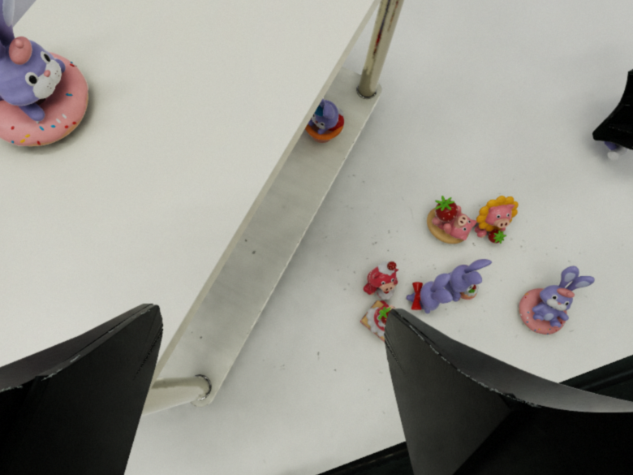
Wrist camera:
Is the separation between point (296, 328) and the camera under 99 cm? Yes
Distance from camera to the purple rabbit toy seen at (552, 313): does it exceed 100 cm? No
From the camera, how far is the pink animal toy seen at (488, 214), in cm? Approx. 59.2 cm
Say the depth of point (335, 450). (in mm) Approx. 519 mm
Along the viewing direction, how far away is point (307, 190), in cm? Approx. 56.2 cm
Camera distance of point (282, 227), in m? Approx. 0.543 m
